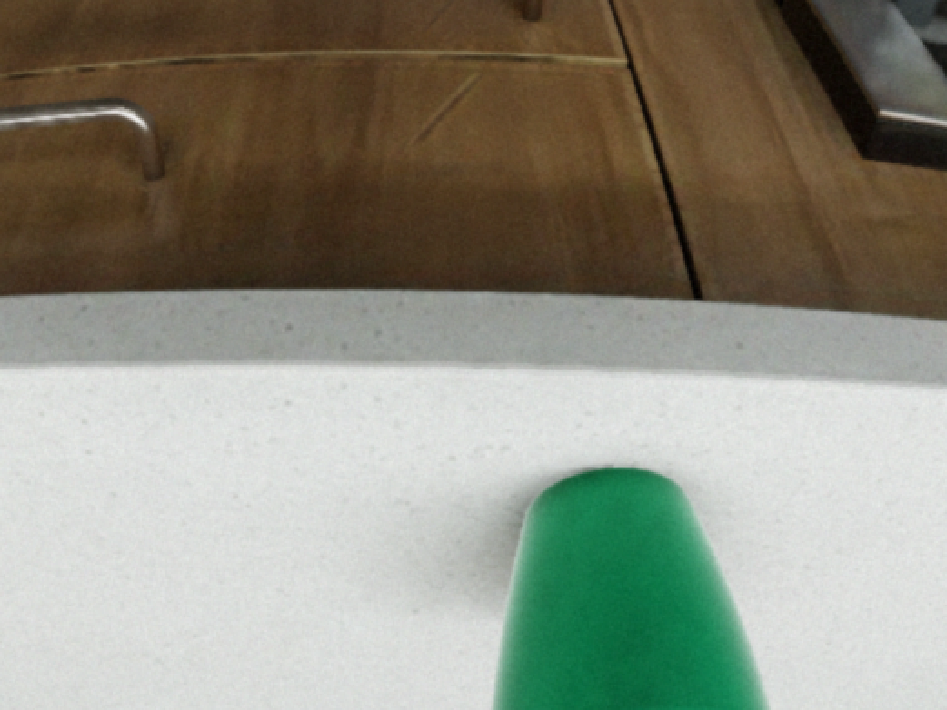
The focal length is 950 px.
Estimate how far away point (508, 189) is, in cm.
30.5
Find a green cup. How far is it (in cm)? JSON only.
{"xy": [651, 609], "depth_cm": 22.5}
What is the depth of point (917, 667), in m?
0.388
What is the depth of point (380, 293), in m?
0.246
